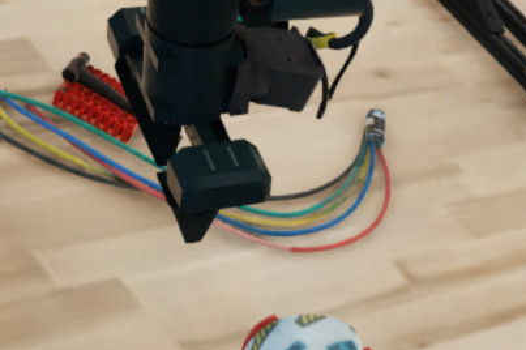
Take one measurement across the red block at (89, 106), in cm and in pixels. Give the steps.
True size ≈ 6.8 cm
Edges: (57, 89), (134, 130)
Size in pixels = √((134 - 57)² + (130 - 89)²) = 87 px
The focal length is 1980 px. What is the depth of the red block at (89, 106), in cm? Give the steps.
Distance from the camera = focal length × true size / size in pixels = 1980 × 6.8 / 87 = 154.8 cm
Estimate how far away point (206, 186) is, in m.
1.217
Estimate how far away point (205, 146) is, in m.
1.239
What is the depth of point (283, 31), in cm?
130.3
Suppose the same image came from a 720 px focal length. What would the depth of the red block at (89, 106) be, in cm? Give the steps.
Distance from the camera = focal length × true size / size in pixels = 720 × 6.8 / 87 = 56.3 cm
